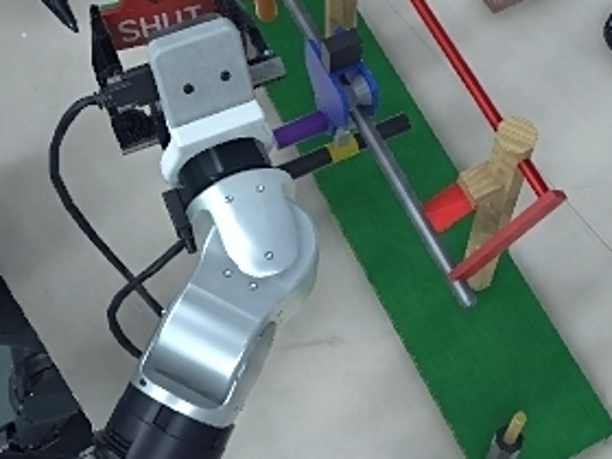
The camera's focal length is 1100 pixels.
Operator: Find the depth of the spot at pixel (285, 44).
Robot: 934 mm.
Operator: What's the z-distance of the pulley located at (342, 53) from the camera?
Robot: 705 mm.
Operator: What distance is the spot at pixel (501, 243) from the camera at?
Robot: 660 mm.
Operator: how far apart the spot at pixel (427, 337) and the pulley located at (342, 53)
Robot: 233 mm.
